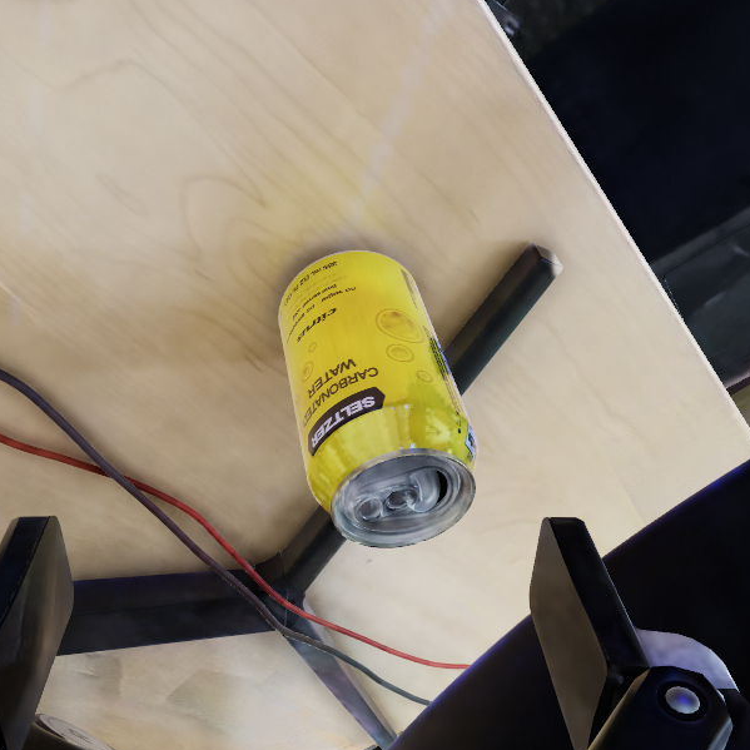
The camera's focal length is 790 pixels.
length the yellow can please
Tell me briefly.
Judging from the image, the yellow can is about 0.127 m long.
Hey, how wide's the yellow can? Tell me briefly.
The estimated width of the yellow can is 0.062 m.
